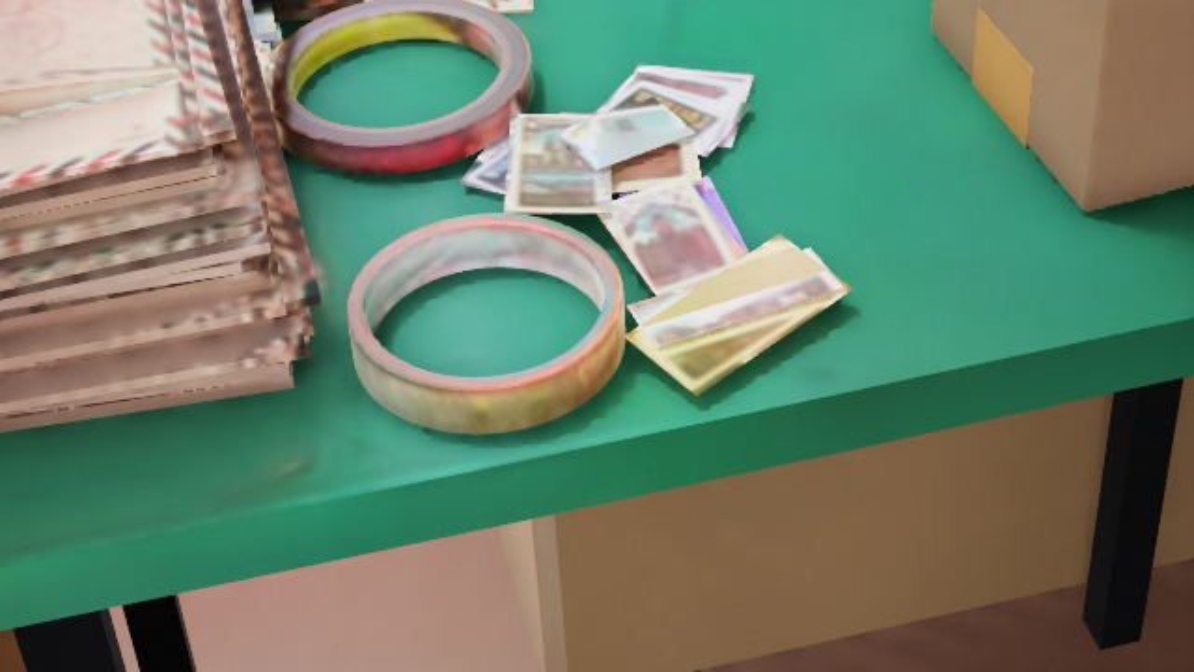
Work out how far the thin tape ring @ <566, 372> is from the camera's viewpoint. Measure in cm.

66.4 centimetres

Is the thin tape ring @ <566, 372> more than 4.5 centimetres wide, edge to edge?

Yes

